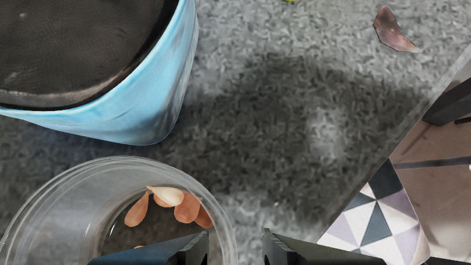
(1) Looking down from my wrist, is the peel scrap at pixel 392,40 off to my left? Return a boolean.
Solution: False
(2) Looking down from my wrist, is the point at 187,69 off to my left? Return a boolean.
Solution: True
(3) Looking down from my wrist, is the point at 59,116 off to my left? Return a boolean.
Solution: True
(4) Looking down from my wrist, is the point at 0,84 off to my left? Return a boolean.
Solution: True
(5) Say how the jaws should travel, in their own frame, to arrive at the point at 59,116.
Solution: Left 3 inches, up 2 inches, forward 1 inch
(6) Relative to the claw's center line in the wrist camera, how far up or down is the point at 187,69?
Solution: Up 3 inches
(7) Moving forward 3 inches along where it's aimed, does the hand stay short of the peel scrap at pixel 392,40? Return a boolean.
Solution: True
